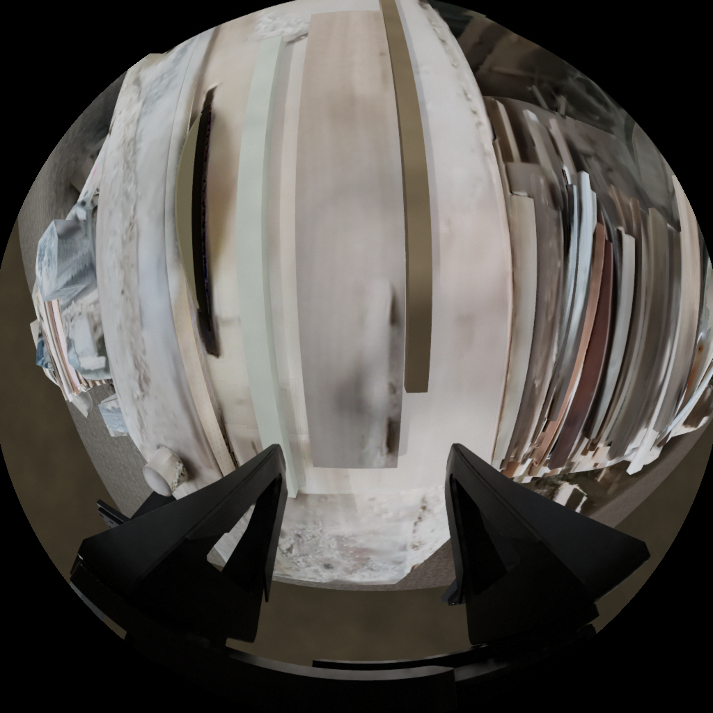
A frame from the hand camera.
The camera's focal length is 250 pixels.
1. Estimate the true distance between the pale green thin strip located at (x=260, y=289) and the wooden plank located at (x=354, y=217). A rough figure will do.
About 6cm, straight-line.
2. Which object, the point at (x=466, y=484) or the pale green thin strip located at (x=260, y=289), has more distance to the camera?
The pale green thin strip located at (x=260, y=289), I'd say.
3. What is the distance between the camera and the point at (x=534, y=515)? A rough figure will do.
The camera is 4cm from the point at (x=534, y=515).
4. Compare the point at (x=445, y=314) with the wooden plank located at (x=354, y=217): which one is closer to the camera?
The closer one is the wooden plank located at (x=354, y=217).
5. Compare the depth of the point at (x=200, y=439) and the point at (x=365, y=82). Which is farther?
The point at (x=200, y=439), by depth.
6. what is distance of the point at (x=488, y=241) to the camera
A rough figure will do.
Maybe 11cm.
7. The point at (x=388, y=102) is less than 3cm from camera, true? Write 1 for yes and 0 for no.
0
